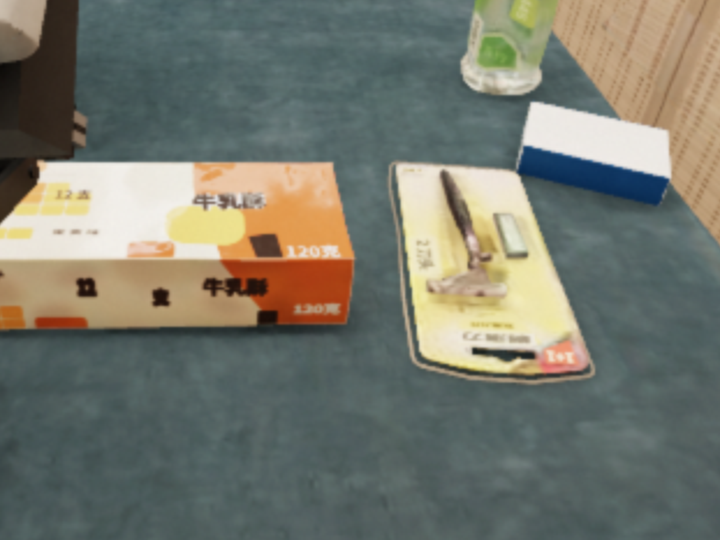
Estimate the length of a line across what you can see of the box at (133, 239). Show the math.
True size ≈ 9.9 cm
Edge pixels: (132, 162), (135, 326)
Apparent size = sqrt((135 - 132)^2 + (326 - 162)^2) = 164 px
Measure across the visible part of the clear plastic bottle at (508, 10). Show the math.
True size ≈ 6.3 cm
Edge pixels: (475, 3), (552, 21)
Apparent size = sqrt((552 - 475)^2 + (21 - 3)^2) = 79 px
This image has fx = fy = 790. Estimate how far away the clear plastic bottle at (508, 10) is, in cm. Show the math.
Distance from the camera = focal length * true size / apparent size = 790 * 6.3 / 79 = 63.0 cm
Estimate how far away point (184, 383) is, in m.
0.415
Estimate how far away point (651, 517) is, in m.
0.369
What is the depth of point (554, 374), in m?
0.434
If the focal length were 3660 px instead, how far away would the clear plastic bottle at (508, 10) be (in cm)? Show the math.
Distance from the camera = focal length * true size / apparent size = 3660 * 6.3 / 79 = 291.9 cm
